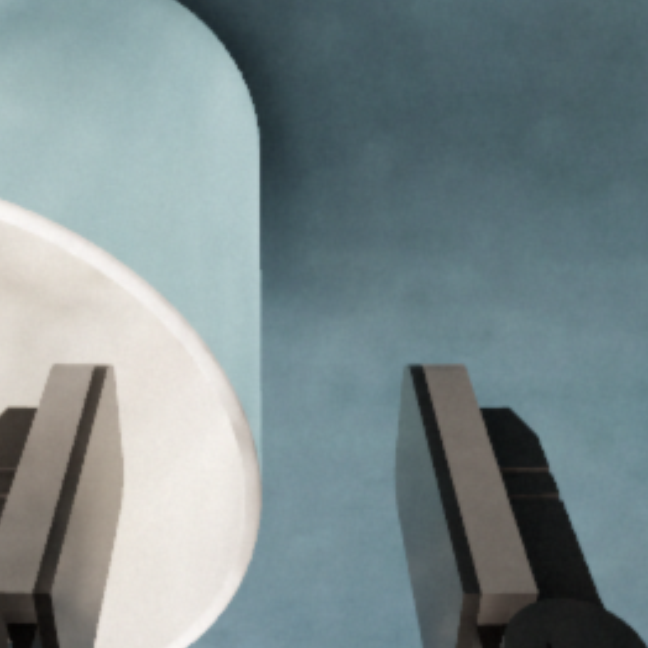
What distance separates point (164,201) from point (515,602) (mm)?
Roughly 59 millimetres
Checking: how far is point (68,409) from my camera right now (mm)?
Roughly 111 millimetres
Depth estimate for point (144,263), please. Give it in mm.
Roughly 105 millimetres
Quick one: depth of point (65,387) (mm)?
Roughly 114 millimetres
Find the real distance, not the image one, between point (382,48) and point (441,142). Give it in mm.
Roughly 23 millimetres
How far into the scene is point (441,142), counting from the camera (mm)?
Roughly 202 millimetres
Which is closer to where the photo was taken from, point (164,201) or point (515,602)?
Point (515,602)
how about point (382,48), is it farther than 500 millimetres from the camera
(yes/no)
No
